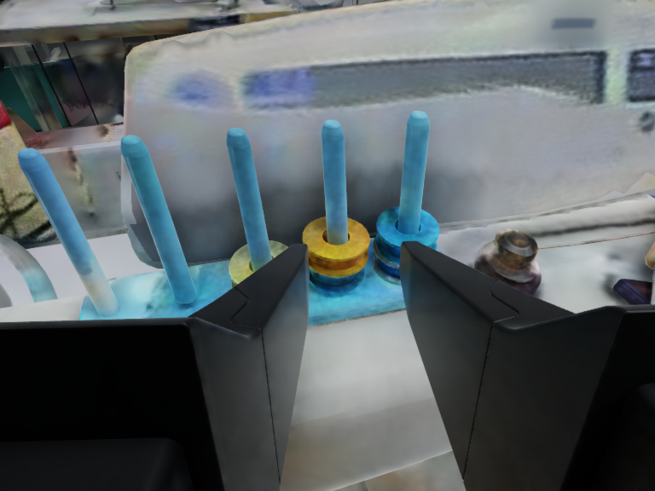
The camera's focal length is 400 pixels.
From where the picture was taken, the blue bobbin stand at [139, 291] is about 13.9 centimeters away.
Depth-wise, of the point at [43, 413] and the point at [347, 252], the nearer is the point at [43, 413].
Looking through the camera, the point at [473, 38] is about 15.3 centimeters away.
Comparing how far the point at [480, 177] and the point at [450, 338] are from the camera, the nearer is the point at [450, 338].
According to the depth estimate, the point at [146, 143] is 13.1 centimeters from the camera.
